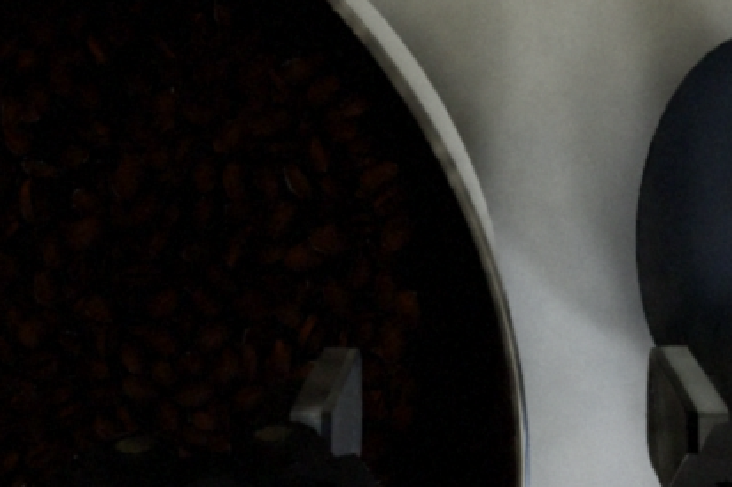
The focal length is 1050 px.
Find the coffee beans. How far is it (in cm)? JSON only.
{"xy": [247, 46], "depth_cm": 26.2}
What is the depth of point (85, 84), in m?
0.258
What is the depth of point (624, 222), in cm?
28.1
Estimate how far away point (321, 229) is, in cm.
26.5
